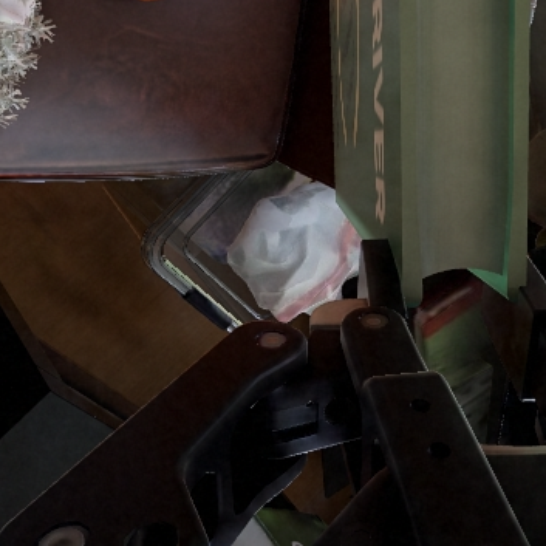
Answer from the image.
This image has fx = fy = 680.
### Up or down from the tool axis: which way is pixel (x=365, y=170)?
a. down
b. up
b. up

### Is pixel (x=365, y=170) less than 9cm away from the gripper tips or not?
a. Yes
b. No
a. Yes

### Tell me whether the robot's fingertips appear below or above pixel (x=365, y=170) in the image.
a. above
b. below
b. below

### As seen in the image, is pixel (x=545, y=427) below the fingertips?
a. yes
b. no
a. yes

